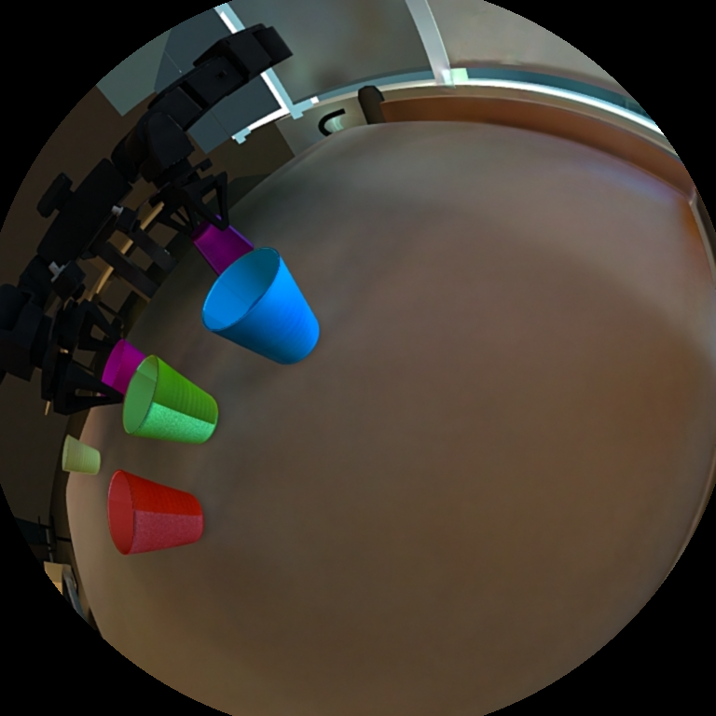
camera-to-blue plastic cup @ <258, 319> distance ... 6in
the red plastic cup @ <176, 522> depth from viewpoint ... 6in
depth at the green plastic cup @ <165, 392> ... 7in
the red plastic cup @ <176, 522> / the spot at pixel <502, 196> distance ... 18in
